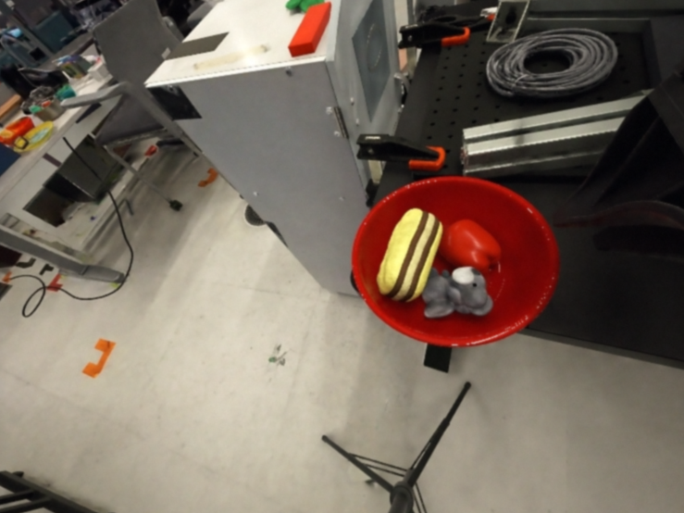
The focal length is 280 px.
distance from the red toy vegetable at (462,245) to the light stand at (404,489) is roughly 18.4 inches
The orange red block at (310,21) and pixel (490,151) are 10.0 inches apart.
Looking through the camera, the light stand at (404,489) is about 18.8 inches away.
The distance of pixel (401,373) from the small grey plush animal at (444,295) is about 28.7 inches.
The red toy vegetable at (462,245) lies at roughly 9.6 inches from the camera.
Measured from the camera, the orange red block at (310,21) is 12.5 inches away.
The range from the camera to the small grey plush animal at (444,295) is 9.4 inches.
